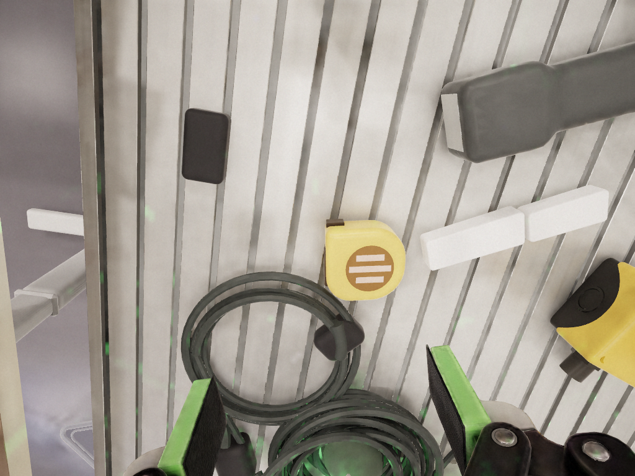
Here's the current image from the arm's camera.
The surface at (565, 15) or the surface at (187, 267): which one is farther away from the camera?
the surface at (187, 267)
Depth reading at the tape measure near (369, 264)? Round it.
27 centimeters
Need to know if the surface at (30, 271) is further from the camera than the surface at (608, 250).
yes
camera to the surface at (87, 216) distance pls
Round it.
30 centimeters
